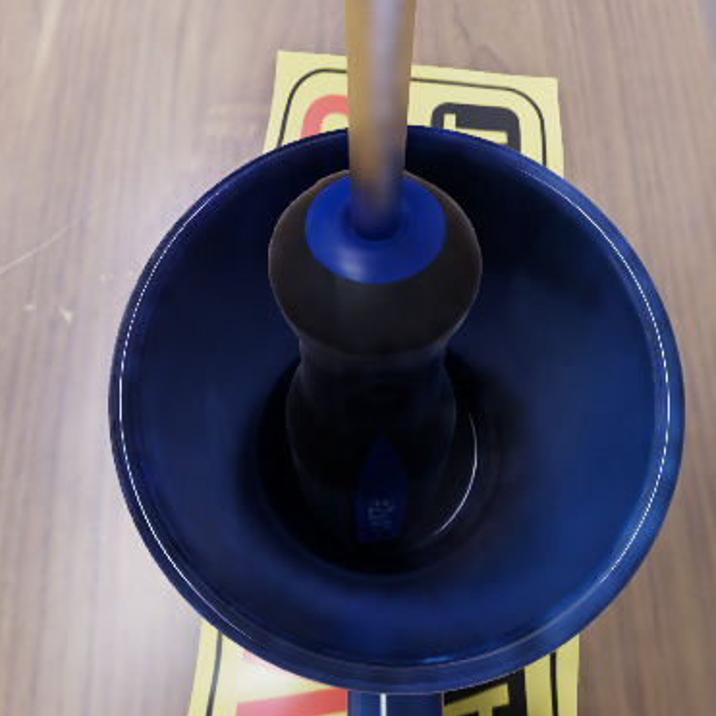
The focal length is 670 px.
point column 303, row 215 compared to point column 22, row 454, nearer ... point column 303, row 215
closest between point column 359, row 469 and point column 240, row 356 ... point column 359, row 469
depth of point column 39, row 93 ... 0.230 metres
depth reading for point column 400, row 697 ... 0.104 metres
